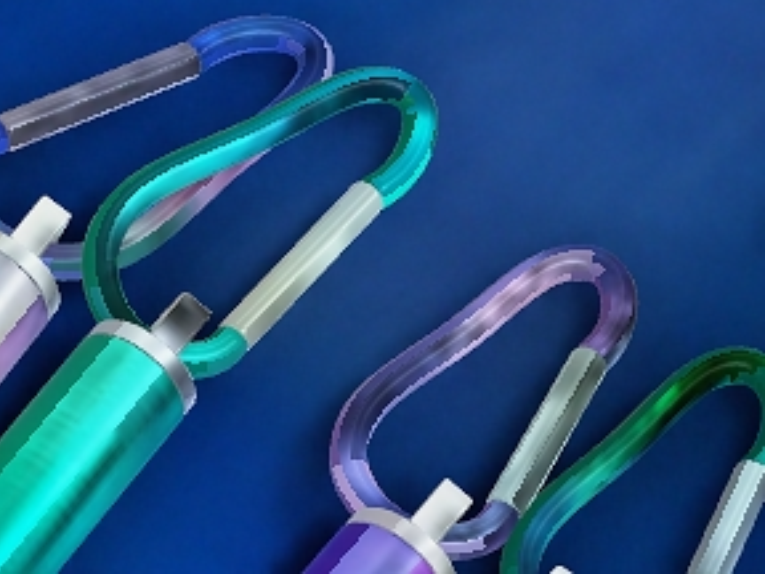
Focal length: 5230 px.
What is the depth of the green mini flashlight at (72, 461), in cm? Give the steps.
Actual span ≈ 1.3 cm
Edges: (19, 416), (116, 498)
Span in the image = √((116 − 19)² + (498 − 416)²) = 127 px
Depth = focal length × actual span ÷ span in the image = 5230 × 1.3 ÷ 127 = 53.5 cm
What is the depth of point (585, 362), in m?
0.530
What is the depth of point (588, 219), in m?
0.547
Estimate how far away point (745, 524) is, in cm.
52.0
